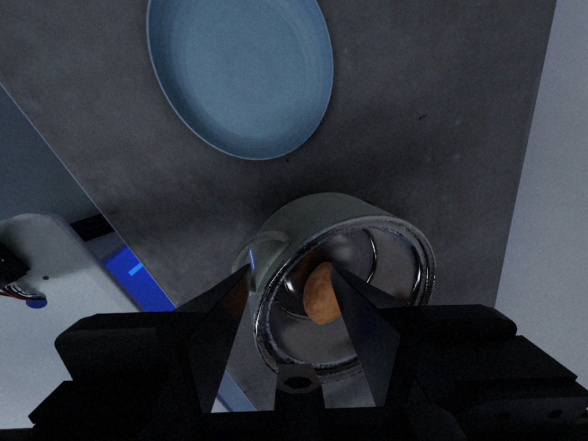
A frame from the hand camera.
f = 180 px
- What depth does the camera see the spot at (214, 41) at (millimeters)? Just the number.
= 205
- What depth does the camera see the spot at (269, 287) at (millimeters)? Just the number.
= 172
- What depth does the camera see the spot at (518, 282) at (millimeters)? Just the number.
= 510
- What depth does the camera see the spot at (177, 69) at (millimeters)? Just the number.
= 202
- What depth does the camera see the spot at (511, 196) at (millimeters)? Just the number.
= 440
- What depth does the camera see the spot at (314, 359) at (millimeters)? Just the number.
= 252
